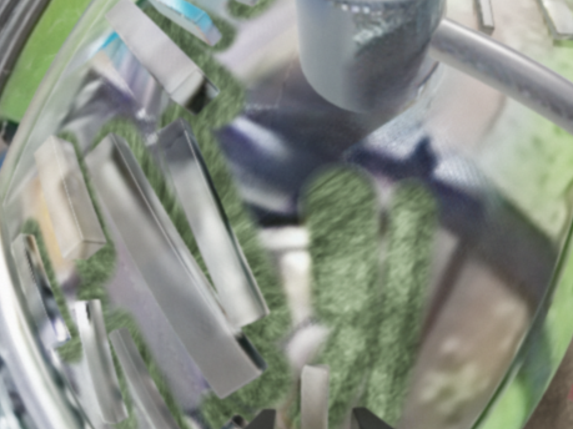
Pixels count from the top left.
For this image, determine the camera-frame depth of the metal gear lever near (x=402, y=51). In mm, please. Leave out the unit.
87
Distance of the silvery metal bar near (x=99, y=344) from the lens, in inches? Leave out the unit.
5.1
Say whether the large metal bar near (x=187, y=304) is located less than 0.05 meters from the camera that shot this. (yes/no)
no
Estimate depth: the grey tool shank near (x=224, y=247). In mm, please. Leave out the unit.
119
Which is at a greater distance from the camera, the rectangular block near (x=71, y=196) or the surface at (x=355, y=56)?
rectangular block near (x=71, y=196)
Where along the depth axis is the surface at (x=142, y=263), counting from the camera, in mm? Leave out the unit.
123
